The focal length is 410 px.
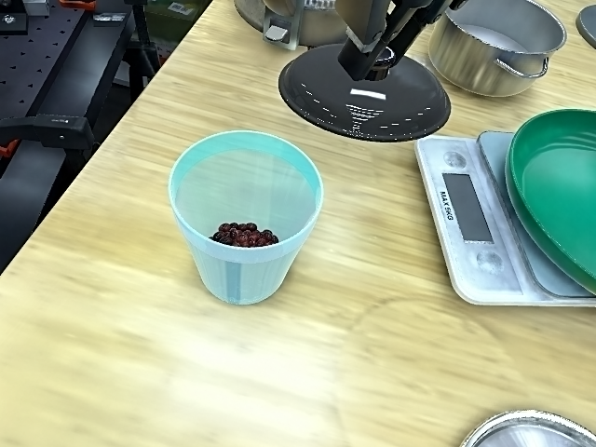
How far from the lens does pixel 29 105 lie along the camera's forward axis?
0.394 metres

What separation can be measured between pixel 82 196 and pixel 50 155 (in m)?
0.138

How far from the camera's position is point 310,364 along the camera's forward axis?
0.770ft

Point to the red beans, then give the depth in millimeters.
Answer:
(241, 235), 255 millimeters

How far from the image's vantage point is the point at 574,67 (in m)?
0.464

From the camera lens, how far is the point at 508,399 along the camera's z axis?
239 millimetres

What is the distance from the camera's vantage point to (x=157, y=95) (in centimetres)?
34.4

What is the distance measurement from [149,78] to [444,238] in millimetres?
532

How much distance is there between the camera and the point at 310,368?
234mm

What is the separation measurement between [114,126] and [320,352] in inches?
53.67

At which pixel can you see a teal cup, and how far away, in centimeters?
(238,178), 24.2 centimeters

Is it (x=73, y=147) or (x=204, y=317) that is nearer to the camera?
(x=204, y=317)

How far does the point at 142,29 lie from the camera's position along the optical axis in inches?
21.75

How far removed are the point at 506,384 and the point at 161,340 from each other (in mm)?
205

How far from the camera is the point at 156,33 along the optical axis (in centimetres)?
142.6

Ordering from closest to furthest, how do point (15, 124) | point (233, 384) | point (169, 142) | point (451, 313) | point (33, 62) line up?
point (233, 384)
point (451, 313)
point (169, 142)
point (15, 124)
point (33, 62)

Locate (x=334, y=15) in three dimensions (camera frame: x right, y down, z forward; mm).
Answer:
(35, -199, 391)

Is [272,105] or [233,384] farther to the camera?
[272,105]

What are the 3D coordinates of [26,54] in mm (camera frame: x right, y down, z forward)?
(-291, -181, 437)
